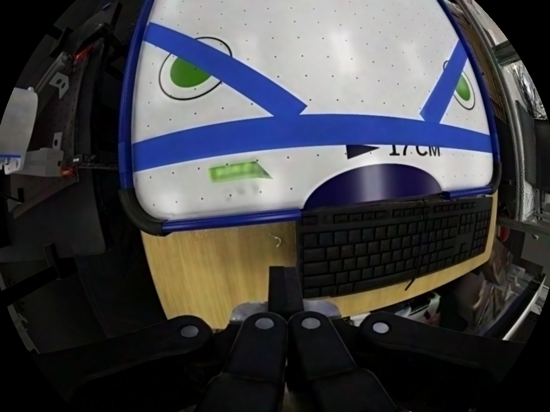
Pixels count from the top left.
pixel (273, 181) depth from viewpoint (m): 0.161
pixel (357, 355) camera depth (m): 0.036
pixel (444, 81) depth value (m): 0.150
pixel (338, 55) depth (from camera) (m): 0.147
measured depth of pixel (400, 344) (m): 0.031
pixel (275, 296)-pixel (364, 238) closer to camera: pixel (275, 296)
Euclidean pixel (400, 344)–pixel (364, 238) (m): 0.215
